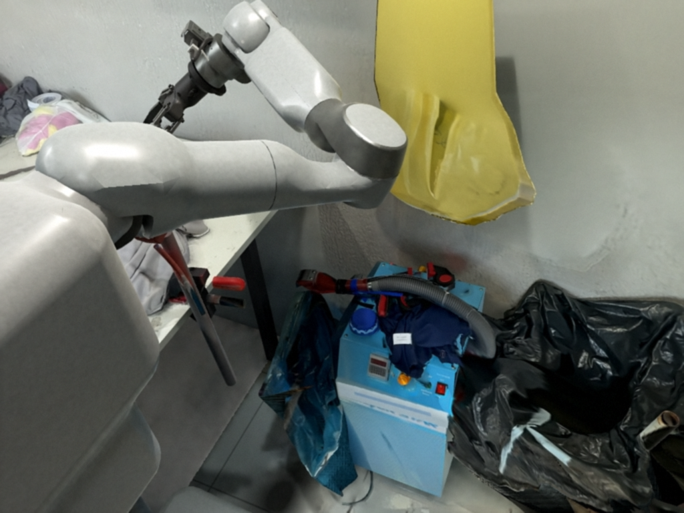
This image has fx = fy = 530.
Work out how much farther the blue plastic bag at 314,431 lies from the camera than the navy cloth at 417,322 does.
Depth difference is 0.28 m.
From the camera's point of view, which is nearer: the spot at 355,455 or the spot at 342,84?
It looks like the spot at 342,84 is nearer.
How far is the spot at 470,437 from me, looking through this camera?
It's roughly 1.27 m from the lens.
Estimate how far from the lens the spot at 276,329 is.
It's 2.05 m away.
How far from the camera would you say the spot at 506,301 is?
Around 1.46 m.
What depth would a depth sensor at the camera report for the spot at 395,259?
I'd say 1.53 m.
What's the camera's distance to the spot at 234,92?
I'd say 1.37 m.
